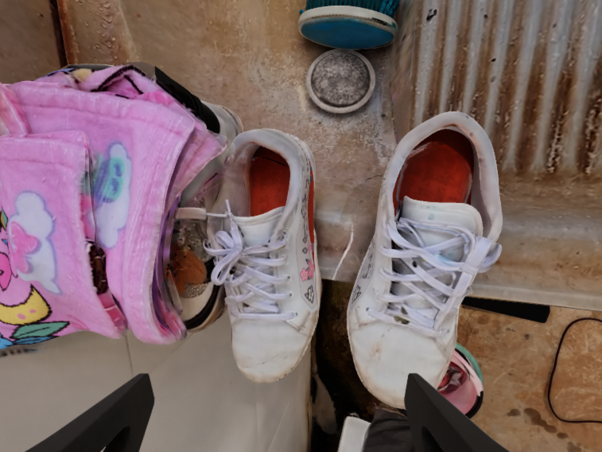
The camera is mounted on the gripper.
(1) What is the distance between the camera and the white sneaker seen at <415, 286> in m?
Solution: around 0.197 m
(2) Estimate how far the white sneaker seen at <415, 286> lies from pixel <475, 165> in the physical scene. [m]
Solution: around 0.104 m
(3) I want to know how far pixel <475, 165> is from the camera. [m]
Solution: around 0.223 m
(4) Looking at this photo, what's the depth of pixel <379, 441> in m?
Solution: around 1.223 m
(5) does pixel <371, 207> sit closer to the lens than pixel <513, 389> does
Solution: yes
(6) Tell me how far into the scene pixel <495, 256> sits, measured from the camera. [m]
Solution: around 0.172 m
